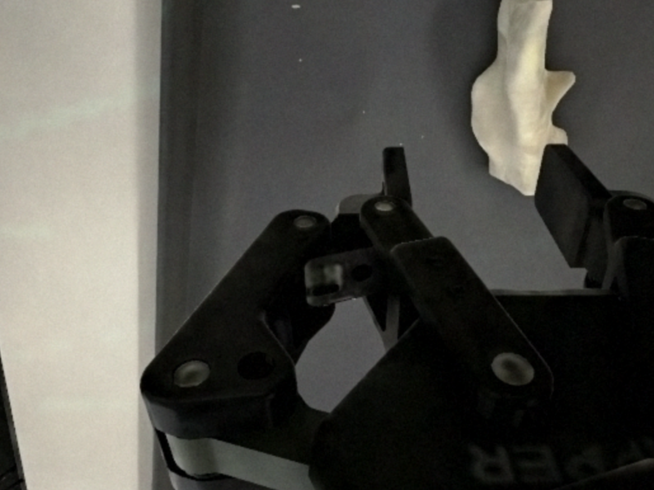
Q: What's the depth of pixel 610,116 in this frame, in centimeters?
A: About 23.6 cm.
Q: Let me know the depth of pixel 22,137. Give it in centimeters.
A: About 26.1 cm from the camera.
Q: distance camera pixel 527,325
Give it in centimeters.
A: Maybe 9.1 cm.
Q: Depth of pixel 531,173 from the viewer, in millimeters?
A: 221 mm or so.
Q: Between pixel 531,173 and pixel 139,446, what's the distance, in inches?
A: Straight line: 13.3 in.
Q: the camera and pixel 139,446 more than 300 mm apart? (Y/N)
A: Y
